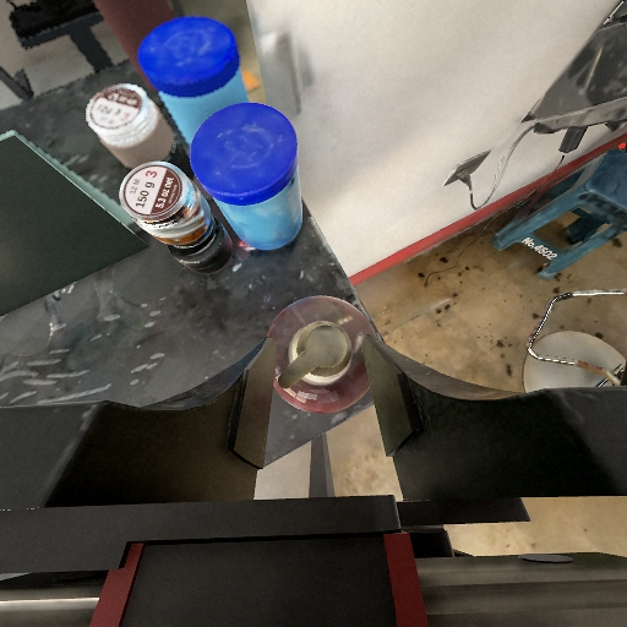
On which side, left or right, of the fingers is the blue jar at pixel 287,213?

left

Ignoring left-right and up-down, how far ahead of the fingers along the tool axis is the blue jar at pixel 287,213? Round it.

20 cm

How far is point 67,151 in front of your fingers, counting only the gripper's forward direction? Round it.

21 cm

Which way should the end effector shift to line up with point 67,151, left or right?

left

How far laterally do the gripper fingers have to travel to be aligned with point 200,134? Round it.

11 cm left

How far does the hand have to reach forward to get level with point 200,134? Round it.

22 cm

